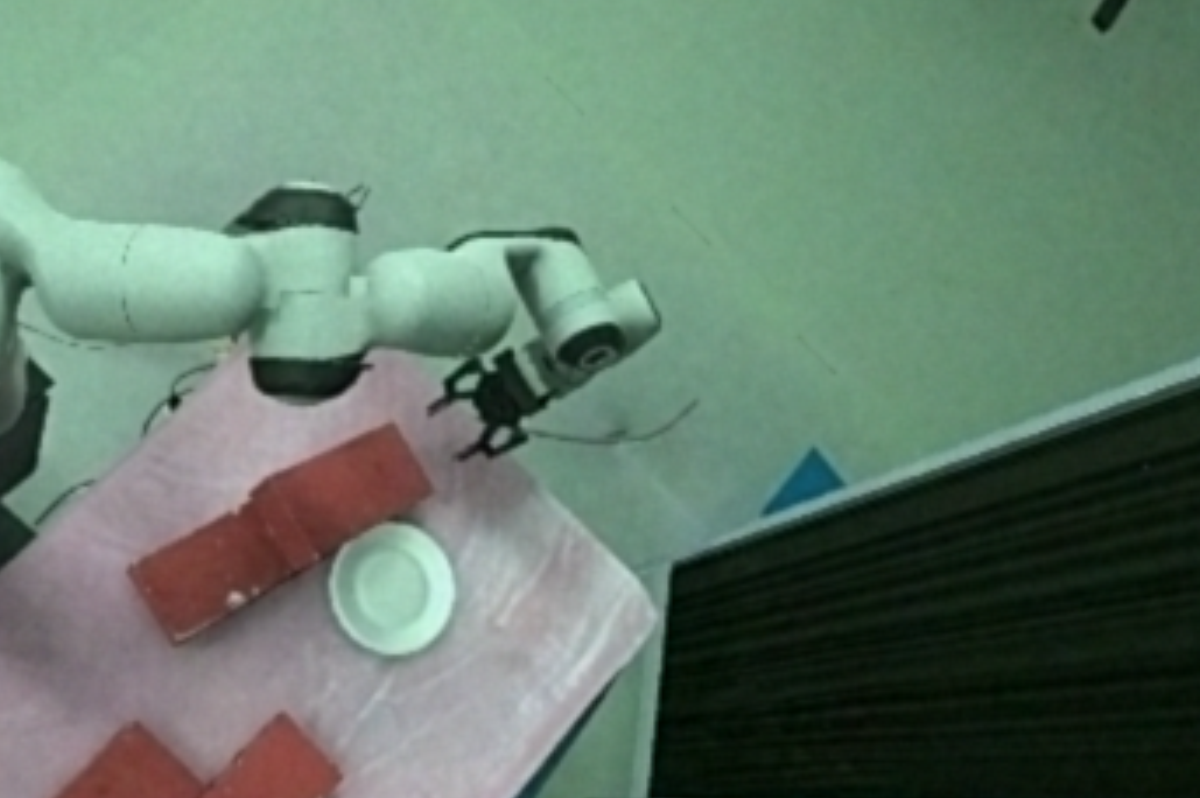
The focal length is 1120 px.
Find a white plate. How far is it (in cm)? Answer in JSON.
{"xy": [397, 568], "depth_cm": 154.8}
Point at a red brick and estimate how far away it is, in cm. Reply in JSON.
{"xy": [306, 523], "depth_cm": 138.3}
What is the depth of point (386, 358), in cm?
163.9
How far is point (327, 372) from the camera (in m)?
1.089
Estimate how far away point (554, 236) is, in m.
1.374
